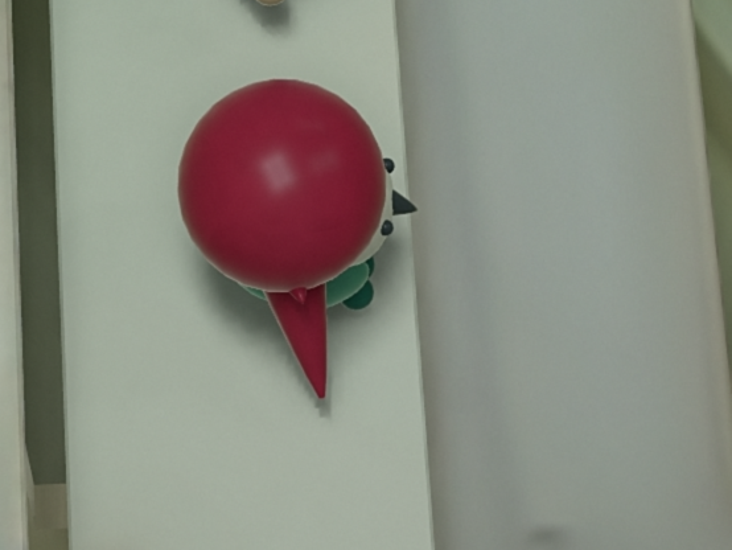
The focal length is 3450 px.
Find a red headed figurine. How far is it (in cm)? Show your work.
Pixel: (297, 212)
Edge pixels: (233, 280), (383, 157)
Apparent size = sqrt((383 - 233)**2 + (280 - 157)**2) = 194 px
Physical size ~ 3.2 cm
Distance = focal length * physical size / apparent size = 3450 * 3.2 / 194 = 56.9 cm
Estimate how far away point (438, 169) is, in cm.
67.6
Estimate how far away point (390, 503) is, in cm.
59.3
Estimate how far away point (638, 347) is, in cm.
66.3
